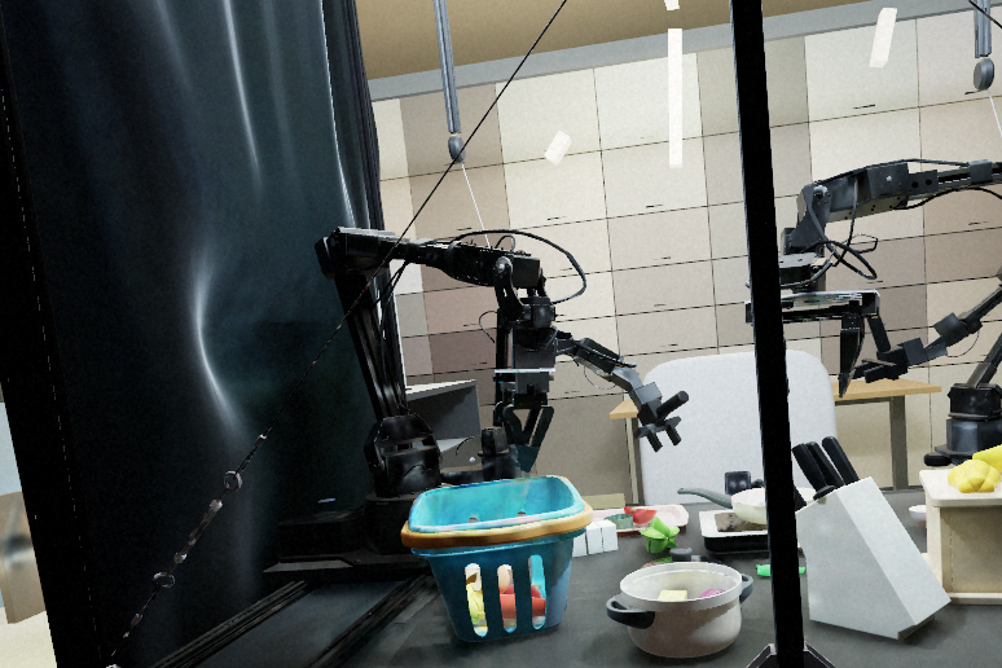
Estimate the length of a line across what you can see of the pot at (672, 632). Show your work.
True size ≈ 12.4 cm
Opposite edges: (605, 609), (740, 609)
Size in the image = 740 - 605 = 135 px
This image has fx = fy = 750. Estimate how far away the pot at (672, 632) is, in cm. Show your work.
Depth = focal length · true size / size in the image = 750 · 12.4 / 135 = 68.9 cm
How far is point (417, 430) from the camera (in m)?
1.064
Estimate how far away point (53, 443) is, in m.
0.631
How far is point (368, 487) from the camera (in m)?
1.325
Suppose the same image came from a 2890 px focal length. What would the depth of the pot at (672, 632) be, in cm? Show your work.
Depth = focal length · true size / size in the image = 2890 · 12.4 / 135 = 265.5 cm
